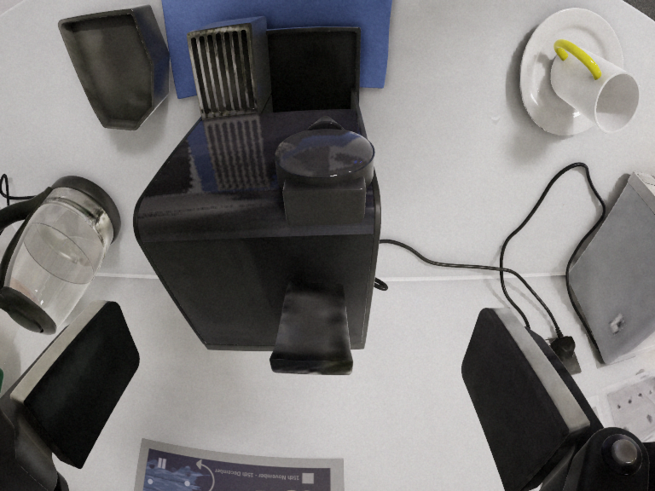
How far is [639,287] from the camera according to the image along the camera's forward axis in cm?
38.3

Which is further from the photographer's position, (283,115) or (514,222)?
(514,222)

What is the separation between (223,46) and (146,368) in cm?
51.1

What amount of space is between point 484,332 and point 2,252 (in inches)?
33.51

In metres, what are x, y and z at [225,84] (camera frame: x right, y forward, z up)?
(-0.100, 0.282, 0.157)

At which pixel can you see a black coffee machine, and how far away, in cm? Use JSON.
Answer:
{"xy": [235, 237], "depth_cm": 20.1}

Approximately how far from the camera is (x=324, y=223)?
197 millimetres

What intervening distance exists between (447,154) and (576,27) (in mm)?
265

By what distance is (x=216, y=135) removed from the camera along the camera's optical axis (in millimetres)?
266

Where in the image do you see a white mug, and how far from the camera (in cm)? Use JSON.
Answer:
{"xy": [588, 89], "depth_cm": 25.1}

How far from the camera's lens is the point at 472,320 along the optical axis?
55.9cm

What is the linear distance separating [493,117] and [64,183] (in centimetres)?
66.6

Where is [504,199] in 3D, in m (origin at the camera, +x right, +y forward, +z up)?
(0.292, 0.481, 0.077)

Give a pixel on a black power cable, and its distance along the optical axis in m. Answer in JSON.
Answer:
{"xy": [593, 340], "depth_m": 0.492}

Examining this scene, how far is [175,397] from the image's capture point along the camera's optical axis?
0.45 m

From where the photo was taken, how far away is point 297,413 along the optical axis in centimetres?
44.8

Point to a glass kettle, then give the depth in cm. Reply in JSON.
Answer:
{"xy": [46, 283], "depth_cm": 33.1}

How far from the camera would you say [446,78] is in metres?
0.34

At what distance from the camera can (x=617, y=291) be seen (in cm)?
44.0

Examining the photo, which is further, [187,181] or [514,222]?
[514,222]

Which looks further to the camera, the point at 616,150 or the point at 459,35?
the point at 616,150
